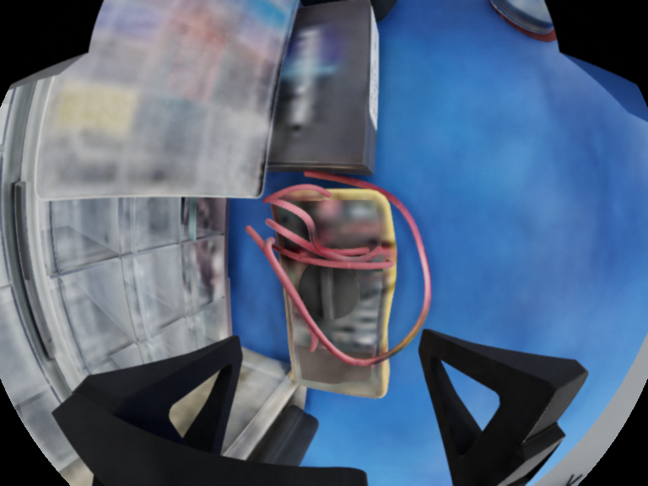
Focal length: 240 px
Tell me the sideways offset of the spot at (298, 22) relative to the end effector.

2.3 centimeters left.

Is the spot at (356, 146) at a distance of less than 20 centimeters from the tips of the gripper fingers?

Yes.

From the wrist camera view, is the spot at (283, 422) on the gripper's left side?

Yes.

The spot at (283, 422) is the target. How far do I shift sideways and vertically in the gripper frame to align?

4.3 centimeters left, 14.6 centimeters down.

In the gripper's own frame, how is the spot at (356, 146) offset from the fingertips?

1.6 centimeters right, 9.7 centimeters up, 5.2 centimeters forward.

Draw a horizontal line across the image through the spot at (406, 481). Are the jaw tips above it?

Yes.

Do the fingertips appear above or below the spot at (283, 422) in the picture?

Above.

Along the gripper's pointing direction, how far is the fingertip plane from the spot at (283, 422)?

5.2 centimeters.

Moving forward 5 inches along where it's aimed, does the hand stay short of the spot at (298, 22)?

No.

